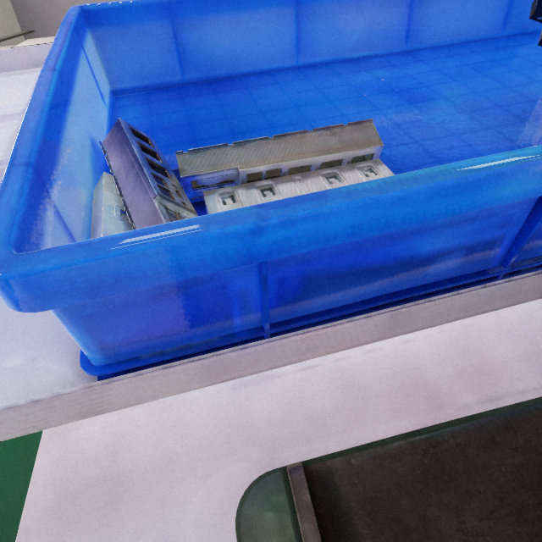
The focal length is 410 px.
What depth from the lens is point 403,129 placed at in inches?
12.51

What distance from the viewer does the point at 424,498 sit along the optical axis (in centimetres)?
36.5

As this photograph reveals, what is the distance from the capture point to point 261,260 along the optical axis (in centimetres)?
13.5

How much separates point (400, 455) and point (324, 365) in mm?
264

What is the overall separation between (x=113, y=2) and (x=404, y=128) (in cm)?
27.3

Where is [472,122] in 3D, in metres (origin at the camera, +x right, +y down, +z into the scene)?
(0.158, -0.116, 0.321)

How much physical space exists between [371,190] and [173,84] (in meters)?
0.346

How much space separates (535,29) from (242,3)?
0.344m

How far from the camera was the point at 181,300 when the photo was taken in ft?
0.499

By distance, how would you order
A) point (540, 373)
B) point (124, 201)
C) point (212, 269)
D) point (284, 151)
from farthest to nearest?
point (540, 373)
point (284, 151)
point (124, 201)
point (212, 269)

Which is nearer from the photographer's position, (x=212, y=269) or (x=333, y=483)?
(x=212, y=269)

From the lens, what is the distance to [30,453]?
1207mm

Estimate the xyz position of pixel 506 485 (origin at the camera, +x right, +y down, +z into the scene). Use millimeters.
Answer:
(211, 192, 368)

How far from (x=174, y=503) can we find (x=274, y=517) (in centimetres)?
19.1

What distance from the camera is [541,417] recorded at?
419 mm

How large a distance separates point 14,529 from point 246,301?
49.40 inches

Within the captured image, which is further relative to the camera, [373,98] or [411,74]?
[411,74]

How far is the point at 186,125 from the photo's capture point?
344 mm

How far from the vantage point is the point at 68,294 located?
0.405ft

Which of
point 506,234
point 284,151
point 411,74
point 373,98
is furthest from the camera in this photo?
point 411,74

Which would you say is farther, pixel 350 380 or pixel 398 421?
pixel 350 380

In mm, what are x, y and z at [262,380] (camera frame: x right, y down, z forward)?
(-13, 172, 644)

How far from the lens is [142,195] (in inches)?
8.14
